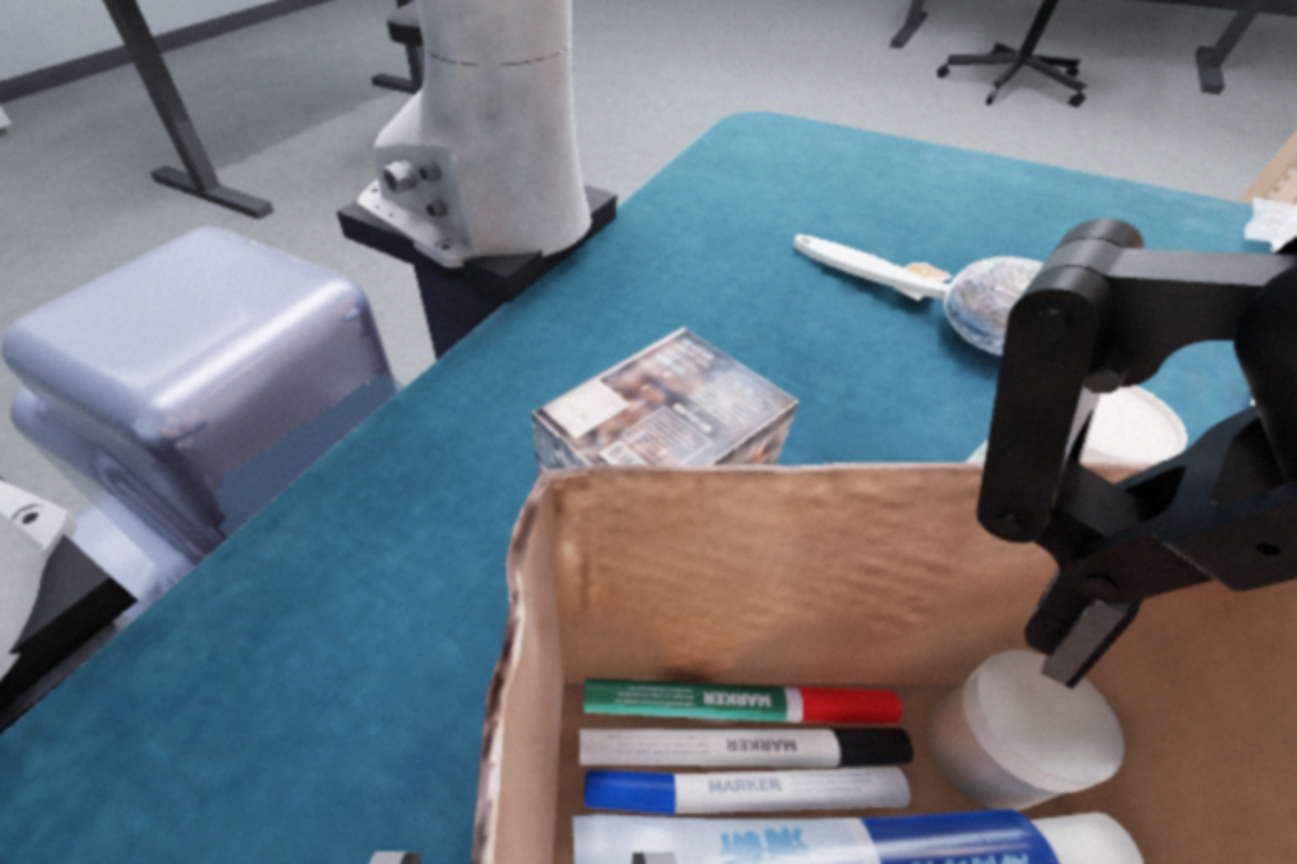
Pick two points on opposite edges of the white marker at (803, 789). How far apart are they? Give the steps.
Physical size ≈ 9.6 cm
Edges: (677, 793), (907, 786)
Size in pixels = √((907 − 677)² + (793 − 786)²) = 230 px
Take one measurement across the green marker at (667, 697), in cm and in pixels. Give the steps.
Physical size ≈ 9.8 cm
Edges: (584, 694), (802, 704)
Size in pixels = √((802 − 584)² + (704 − 694)²) = 218 px
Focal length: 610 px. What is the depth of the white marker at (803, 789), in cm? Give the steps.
Depth = focal length × physical size ÷ size in pixels = 610 × 9.6 ÷ 230 = 25.5 cm
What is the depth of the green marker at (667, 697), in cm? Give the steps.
Depth = focal length × physical size ÷ size in pixels = 610 × 9.8 ÷ 218 = 27.4 cm
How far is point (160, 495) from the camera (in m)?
0.469
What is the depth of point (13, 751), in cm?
28.1
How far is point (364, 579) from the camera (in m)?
0.338
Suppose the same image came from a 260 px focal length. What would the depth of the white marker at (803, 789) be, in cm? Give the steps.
Depth = focal length × physical size ÷ size in pixels = 260 × 9.6 ÷ 230 = 10.9 cm
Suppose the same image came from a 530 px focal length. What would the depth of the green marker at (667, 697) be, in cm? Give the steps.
Depth = focal length × physical size ÷ size in pixels = 530 × 9.8 ÷ 218 = 23.8 cm
